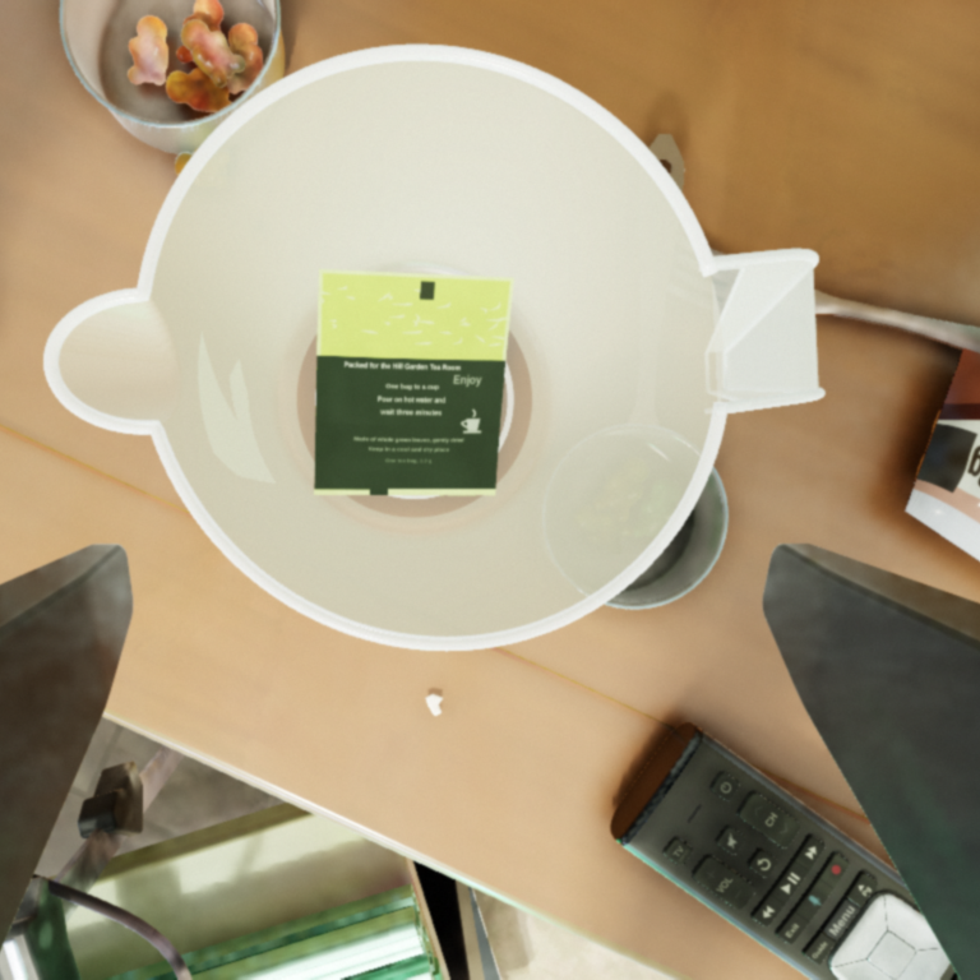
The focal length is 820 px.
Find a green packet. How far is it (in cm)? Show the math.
Location: (393, 398)
Edge pixels: (407, 494), (416, 273)
Apparent span = sqrt((416 - 407)**2 + (494 - 273)**2) = 221 px
Physical span ~ 7.5 cm
Depth = focal length * physical span / apparent span = 820 * 7.5 / 221 = 27.8 cm
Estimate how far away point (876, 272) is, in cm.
30.1
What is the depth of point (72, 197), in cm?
29.9
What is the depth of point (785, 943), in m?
0.28
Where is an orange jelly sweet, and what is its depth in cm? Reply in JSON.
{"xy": [208, 52], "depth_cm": 28.1}
